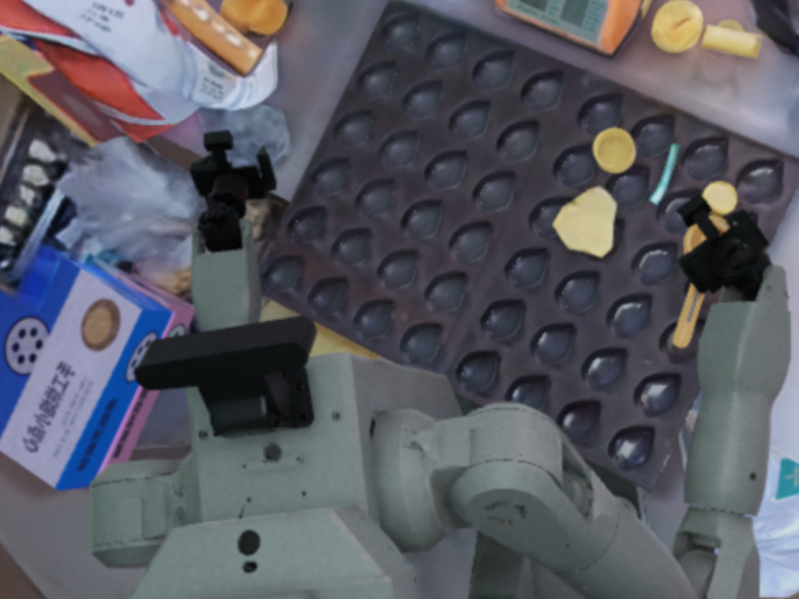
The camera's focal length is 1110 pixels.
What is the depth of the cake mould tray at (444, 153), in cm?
197.3
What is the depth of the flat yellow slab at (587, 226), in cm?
187.2
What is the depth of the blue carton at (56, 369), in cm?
220.9
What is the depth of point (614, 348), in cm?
185.0
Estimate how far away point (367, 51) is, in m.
2.019
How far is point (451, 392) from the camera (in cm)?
153.2
